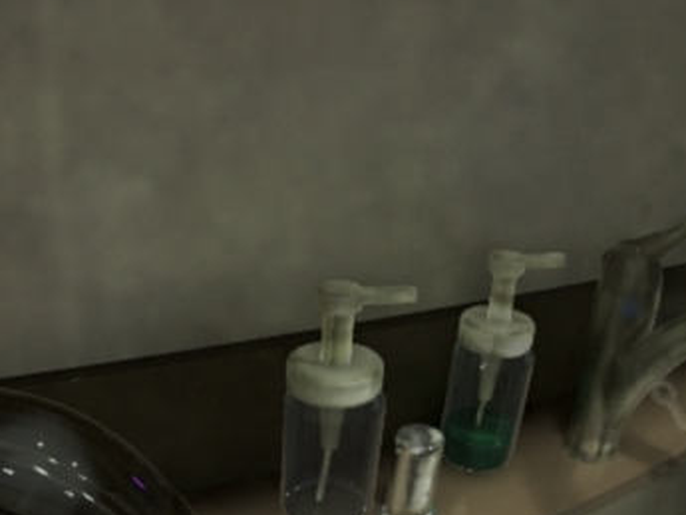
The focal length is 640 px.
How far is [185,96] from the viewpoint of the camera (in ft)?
1.179

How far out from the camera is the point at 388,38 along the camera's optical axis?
410 millimetres

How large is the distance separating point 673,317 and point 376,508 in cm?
43.3

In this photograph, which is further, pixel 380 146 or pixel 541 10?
pixel 541 10

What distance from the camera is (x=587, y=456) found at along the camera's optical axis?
19.10 inches

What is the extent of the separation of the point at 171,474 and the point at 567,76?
0.434m

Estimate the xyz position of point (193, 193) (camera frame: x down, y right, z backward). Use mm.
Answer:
(-39, -90, -380)

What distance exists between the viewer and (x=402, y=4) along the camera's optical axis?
16.05 inches

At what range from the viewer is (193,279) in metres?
0.396

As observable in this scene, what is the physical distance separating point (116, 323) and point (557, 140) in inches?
14.67

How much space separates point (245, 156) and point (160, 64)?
0.078 metres

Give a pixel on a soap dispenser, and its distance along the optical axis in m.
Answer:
(315,414), 0.368 m

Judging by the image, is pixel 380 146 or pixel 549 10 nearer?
pixel 380 146

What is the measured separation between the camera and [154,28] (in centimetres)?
33.8

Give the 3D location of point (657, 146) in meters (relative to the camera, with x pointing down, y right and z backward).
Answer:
(-0.112, 0.312, -0.579)

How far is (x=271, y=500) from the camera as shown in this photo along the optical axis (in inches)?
16.71

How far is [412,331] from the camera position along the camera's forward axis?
47.2cm

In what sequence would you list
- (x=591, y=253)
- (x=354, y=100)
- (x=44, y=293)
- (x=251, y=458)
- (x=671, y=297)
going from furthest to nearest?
(x=671, y=297) → (x=591, y=253) → (x=251, y=458) → (x=354, y=100) → (x=44, y=293)
